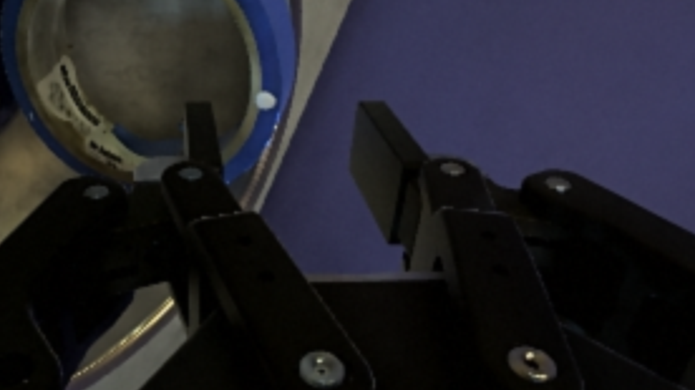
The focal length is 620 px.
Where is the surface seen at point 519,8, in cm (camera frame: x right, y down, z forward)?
(7.7, -9.0, 32.4)

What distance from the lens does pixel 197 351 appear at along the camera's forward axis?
8.3 cm

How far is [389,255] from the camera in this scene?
349 mm

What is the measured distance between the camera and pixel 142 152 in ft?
0.708

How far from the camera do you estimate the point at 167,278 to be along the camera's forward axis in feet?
0.397

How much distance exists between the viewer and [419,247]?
0.418ft

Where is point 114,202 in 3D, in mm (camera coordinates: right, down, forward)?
(-43, 1, 106)

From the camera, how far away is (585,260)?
13.7 cm

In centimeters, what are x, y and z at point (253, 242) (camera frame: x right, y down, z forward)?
(-1.5, 0.7, 9.5)

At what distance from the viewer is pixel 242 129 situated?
192 millimetres

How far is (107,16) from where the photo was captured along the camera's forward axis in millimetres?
215

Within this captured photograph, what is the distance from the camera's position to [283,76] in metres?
0.184
